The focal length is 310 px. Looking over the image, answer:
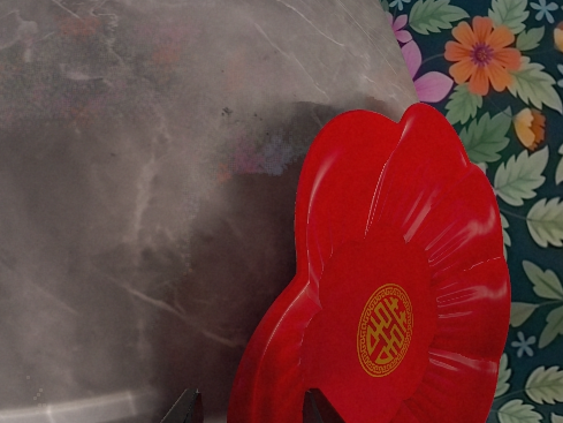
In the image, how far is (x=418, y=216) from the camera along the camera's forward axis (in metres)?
0.193

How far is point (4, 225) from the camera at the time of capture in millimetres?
78

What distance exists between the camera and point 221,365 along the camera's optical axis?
0.384ft

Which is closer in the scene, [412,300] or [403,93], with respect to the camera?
[412,300]

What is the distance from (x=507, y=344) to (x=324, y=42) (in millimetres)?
332

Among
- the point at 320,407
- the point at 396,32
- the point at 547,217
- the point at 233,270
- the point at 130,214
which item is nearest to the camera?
the point at 320,407

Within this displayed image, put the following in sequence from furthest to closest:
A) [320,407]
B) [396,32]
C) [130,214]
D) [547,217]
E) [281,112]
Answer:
1. [396,32]
2. [547,217]
3. [281,112]
4. [130,214]
5. [320,407]

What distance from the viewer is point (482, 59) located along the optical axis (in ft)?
0.814

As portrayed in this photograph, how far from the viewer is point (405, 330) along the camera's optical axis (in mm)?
186

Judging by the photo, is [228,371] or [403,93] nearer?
[228,371]

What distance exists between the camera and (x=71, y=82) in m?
0.099

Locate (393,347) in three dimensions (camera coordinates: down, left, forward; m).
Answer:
(0.086, -0.074, 0.176)

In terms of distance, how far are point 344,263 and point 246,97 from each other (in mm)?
100

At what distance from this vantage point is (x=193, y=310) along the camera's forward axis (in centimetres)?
11.5

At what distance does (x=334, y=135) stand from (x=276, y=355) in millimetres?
83

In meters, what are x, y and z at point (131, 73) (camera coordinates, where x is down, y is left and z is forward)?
(-0.062, 0.064, 0.114)

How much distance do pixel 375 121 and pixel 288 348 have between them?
0.330 feet

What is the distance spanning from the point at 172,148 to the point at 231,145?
0.028 m

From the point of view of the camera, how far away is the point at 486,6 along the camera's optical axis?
226 millimetres

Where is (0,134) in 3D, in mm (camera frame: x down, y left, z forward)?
(-32, 106, 80)

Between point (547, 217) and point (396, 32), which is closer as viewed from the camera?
point (547, 217)

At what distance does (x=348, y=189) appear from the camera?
0.142 metres

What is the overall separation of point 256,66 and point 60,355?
6.42 inches
